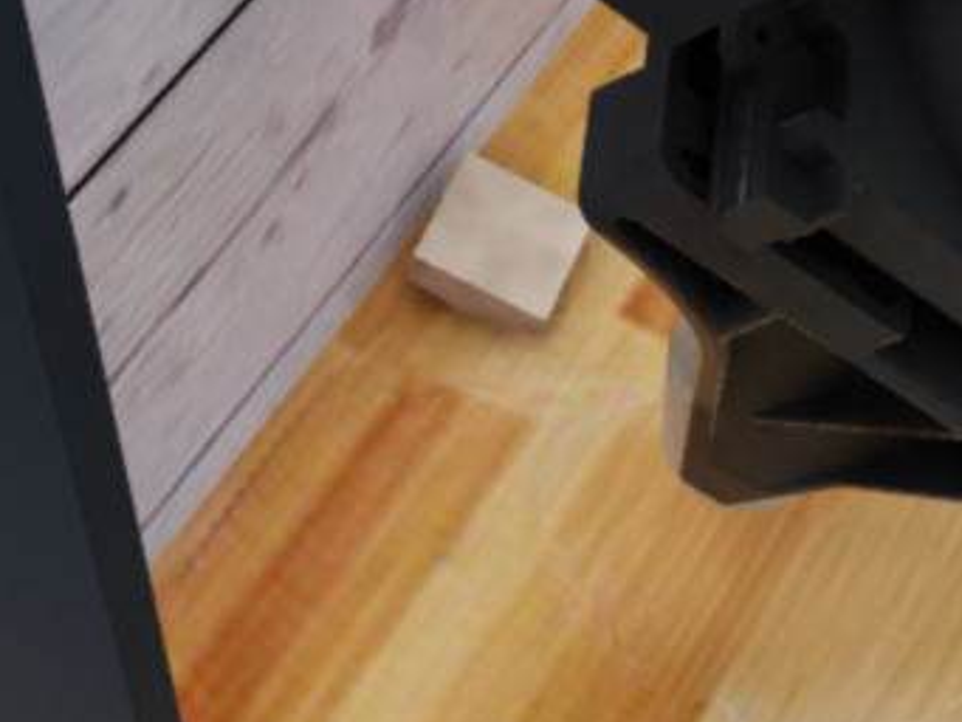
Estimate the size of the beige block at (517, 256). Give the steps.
Physical size ≈ 3.1 cm
Opposite edges: (434, 215), (563, 280)
Apparent size = √((563 - 434)² + (280 - 215)²) = 144 px
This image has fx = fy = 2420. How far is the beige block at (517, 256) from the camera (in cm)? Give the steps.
Distance = focal length × physical size / apparent size = 2420 × 3.1 / 144 = 52.1 cm
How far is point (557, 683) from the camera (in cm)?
48.2
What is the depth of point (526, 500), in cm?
50.2
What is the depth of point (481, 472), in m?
0.504
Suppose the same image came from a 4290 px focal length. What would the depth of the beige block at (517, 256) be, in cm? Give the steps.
Distance = focal length × physical size / apparent size = 4290 × 3.1 / 144 = 92.4 cm
